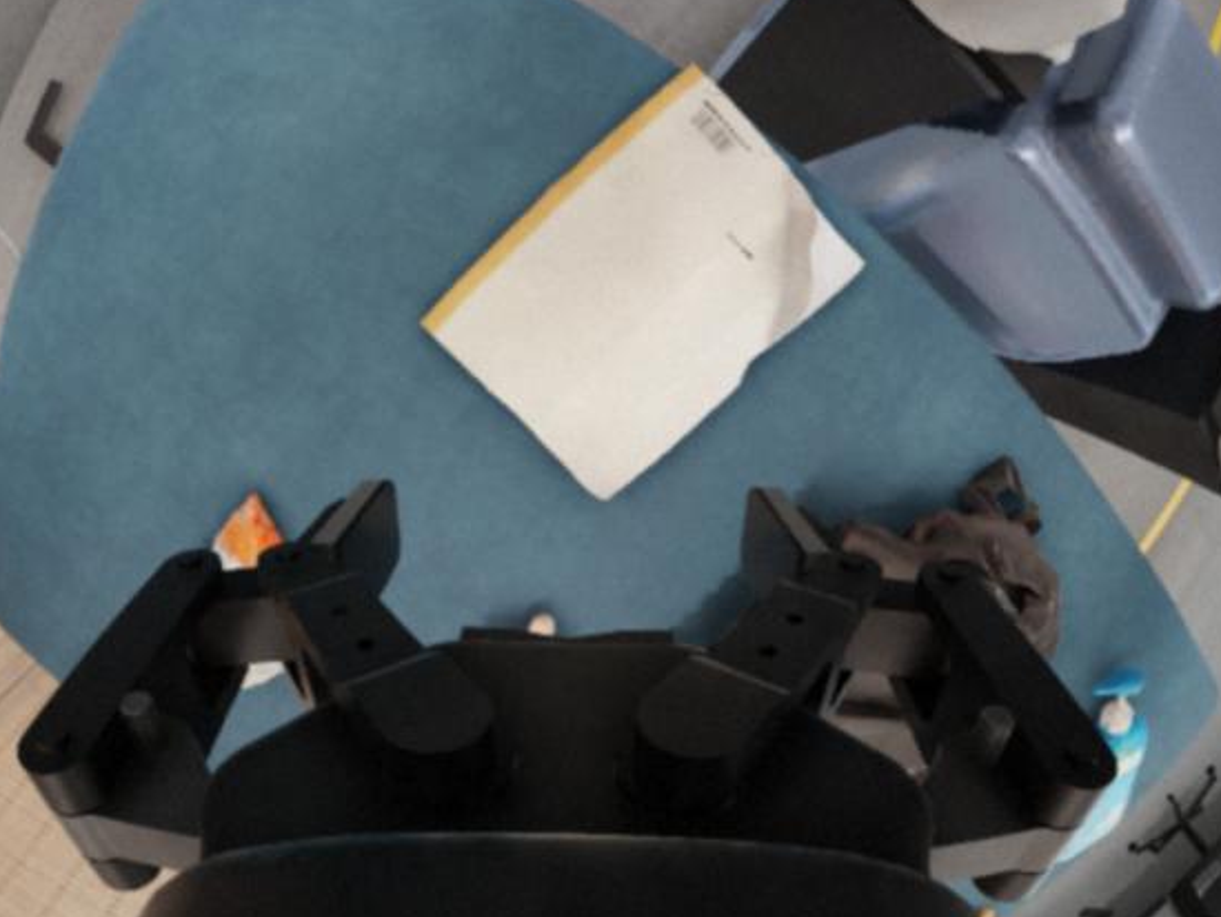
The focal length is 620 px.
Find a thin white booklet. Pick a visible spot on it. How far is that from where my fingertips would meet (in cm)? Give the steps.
Where the fingertips would meet: at (570, 511), depth: about 15.2 cm
Thin white booklet: at (616, 360), depth: about 33.7 cm
Forward = object depth - fingertip depth = 33.7 - 15.2 = 18.5 cm
Right of the fingertips: about 1.8 cm
Down from the fingertips: about -5.9 cm
Total distance = sqrt(forward^2 + right^2 + down^2) = sqrt(18.5^2 + 1.8^2 + (-5.9)^2) = 19.5 cm
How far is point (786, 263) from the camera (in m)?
0.322
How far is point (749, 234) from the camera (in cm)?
32.0
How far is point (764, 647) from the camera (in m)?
0.073
